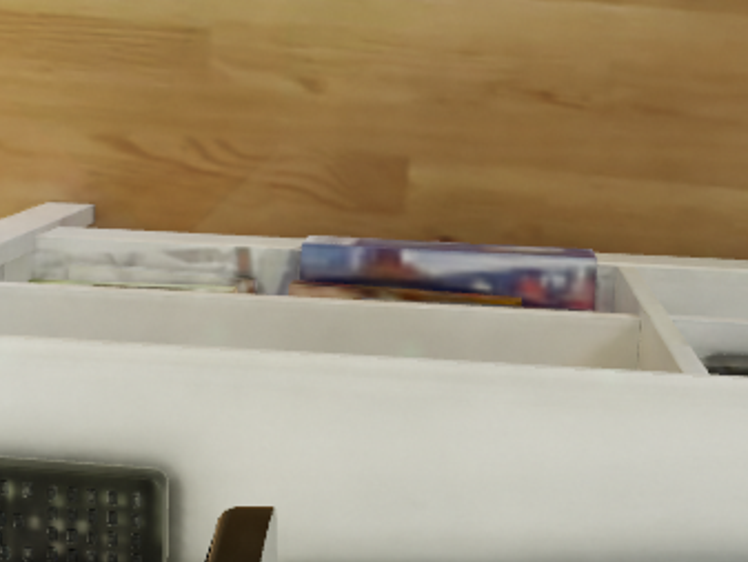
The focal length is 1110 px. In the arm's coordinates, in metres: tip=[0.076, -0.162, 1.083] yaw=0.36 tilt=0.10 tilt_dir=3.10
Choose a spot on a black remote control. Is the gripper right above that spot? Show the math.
Black remote control: pixel (43, 518)
Where the gripper would land: (494, 116)
Offset right in the image ≈ -0.224 m
Offset up in the image ≈ -0.156 m
Image right, in the arm's axes = (cos(yaw), sin(yaw)) = (cos(0.36), sin(0.36)) = (0.936, 0.352)
Image up, in the arm's axes = (-sin(yaw), cos(yaw)) = (-0.352, 0.936)
Move = offset right × image right + offset up × image up = -0.224 × (0.936, 0.352) + (-0.156) × (-0.352, 0.936) = (-0.155, -0.225) m
Target = tip + move = (0.076, -0.162) + (-0.155, -0.225) = (-0.079, -0.387) m
Length of the move = √((-0.155)² + (-0.225)²) = 0.273 m
Lined up (within 0.02 m)? 0.273 ≥ 0.02, so no
